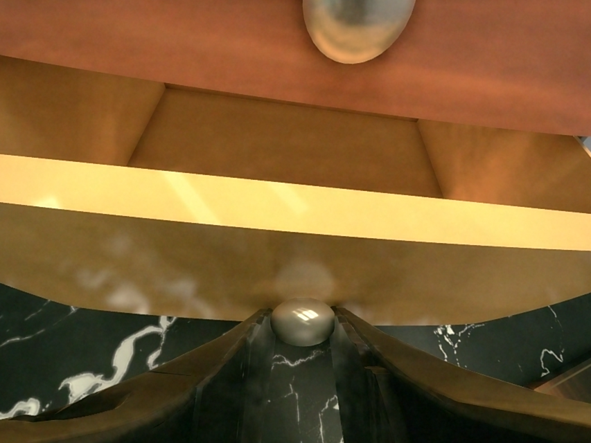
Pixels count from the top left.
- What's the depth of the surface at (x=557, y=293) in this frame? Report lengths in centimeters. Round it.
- Around 10 cm.
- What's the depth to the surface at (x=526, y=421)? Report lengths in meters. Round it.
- Around 0.02 m.
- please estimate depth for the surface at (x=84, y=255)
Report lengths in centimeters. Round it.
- Around 7 cm.
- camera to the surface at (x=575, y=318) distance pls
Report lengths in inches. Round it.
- Around 10 in.
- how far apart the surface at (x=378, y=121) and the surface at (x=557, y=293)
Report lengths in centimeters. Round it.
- Around 17 cm.
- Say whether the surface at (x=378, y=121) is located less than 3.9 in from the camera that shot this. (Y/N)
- N.
